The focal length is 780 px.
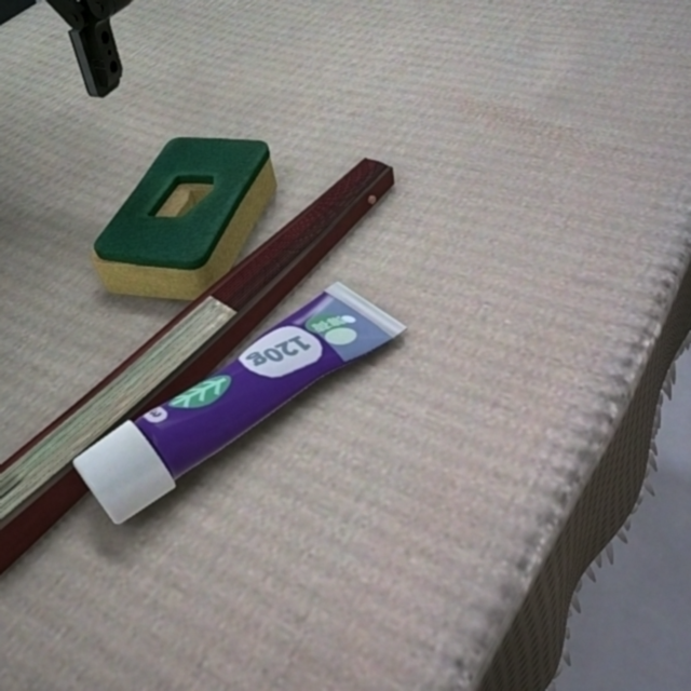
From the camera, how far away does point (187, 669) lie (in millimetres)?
295

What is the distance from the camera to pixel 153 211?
436 millimetres

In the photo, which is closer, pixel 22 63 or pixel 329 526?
pixel 329 526

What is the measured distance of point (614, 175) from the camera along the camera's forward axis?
0.448m

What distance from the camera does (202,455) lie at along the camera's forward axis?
1.113 ft

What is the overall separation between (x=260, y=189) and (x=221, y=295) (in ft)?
0.288

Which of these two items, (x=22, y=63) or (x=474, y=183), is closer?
(x=474, y=183)

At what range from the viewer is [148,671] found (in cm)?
29.6

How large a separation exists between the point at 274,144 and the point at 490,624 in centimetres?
34.2

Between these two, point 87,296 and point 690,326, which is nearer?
point 87,296

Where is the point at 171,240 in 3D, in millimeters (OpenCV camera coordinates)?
(-92, -56, 413)

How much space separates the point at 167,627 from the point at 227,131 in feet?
1.128

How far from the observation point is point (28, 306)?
443mm

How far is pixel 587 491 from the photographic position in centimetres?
33.8

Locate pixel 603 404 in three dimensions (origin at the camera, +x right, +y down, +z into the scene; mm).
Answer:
(115, 26, 347)

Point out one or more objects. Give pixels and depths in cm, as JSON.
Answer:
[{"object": "yellow green sponge", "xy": [206, 234], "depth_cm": 41.1}, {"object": "purple toothpaste tube", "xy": [360, 323], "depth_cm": 38.6}]

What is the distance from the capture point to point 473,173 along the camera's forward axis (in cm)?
46.7

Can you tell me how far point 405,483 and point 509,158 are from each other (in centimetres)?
23.3
